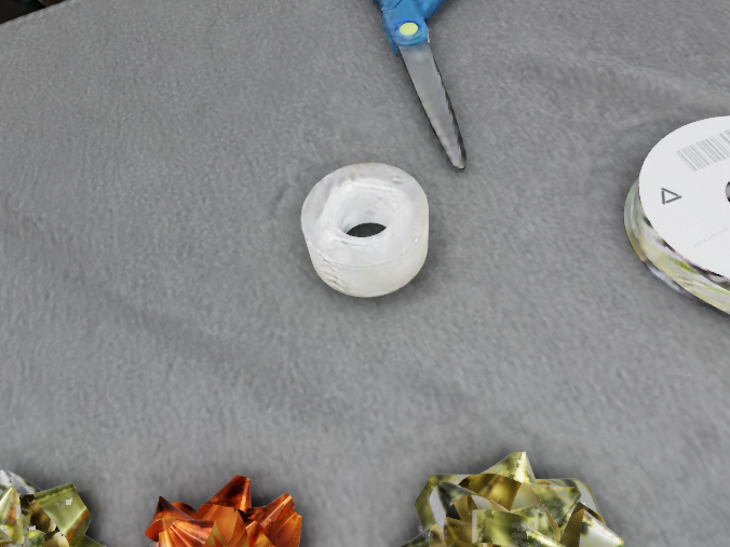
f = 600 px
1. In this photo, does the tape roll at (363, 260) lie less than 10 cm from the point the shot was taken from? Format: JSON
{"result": false}
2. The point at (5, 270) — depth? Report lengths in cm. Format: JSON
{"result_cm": 28.8}
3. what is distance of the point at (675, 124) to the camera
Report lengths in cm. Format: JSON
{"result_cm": 29.7}
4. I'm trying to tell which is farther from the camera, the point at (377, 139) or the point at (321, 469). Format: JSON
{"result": "point at (377, 139)"}
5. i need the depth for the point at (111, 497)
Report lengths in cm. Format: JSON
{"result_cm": 22.7}
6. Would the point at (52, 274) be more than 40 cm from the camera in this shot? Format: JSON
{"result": false}
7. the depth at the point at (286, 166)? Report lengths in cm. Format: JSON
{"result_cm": 30.6}
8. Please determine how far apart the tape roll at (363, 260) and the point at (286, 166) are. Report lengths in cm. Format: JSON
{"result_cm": 9.1}
